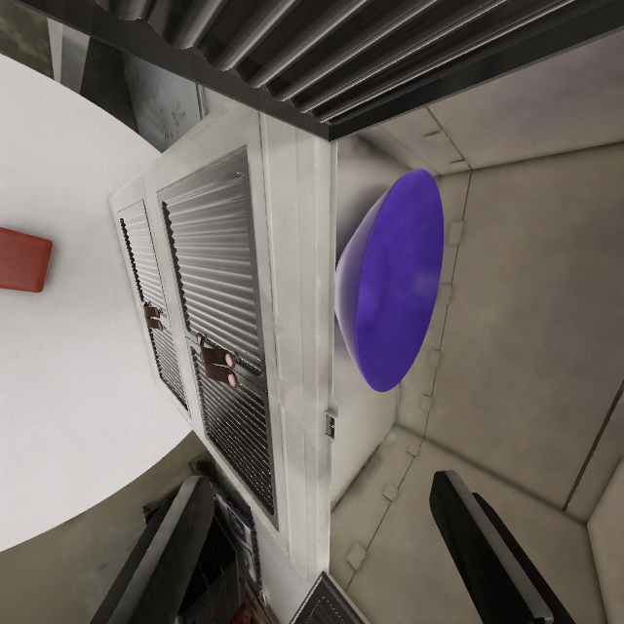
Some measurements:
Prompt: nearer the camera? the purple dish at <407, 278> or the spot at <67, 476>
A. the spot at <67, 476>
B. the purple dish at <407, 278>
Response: B

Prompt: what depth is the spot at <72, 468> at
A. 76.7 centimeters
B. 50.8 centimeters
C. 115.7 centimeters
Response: B

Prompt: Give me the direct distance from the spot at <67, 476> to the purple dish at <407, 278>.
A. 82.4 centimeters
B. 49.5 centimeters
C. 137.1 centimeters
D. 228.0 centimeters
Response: A

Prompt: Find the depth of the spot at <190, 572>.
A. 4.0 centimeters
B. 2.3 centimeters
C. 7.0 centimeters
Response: C

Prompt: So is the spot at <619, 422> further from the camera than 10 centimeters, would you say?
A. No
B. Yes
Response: B

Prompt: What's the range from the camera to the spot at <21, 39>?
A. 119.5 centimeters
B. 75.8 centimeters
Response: B

